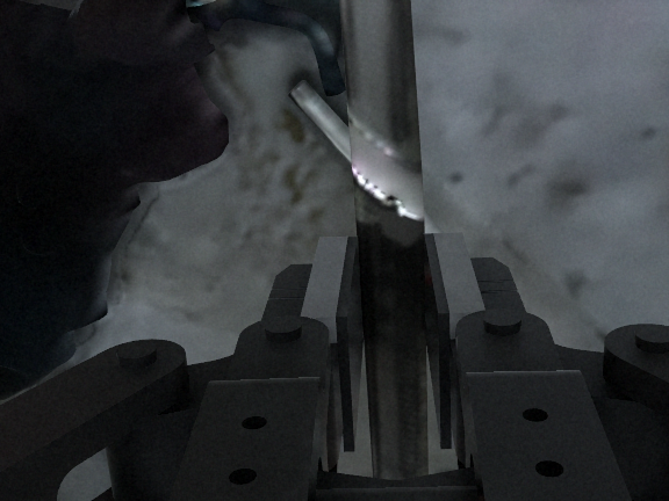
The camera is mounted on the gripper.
Measured from the camera, the closer of point (x=538, y=251) and point (x=308, y=335) is point (x=308, y=335).
The distance from the camera to point (x=326, y=326) is 5 inches.
Out of point (x=437, y=55) and point (x=391, y=75), closest to the camera is point (x=391, y=75).
The image puts point (x=391, y=43) at a depth of 6 inches.
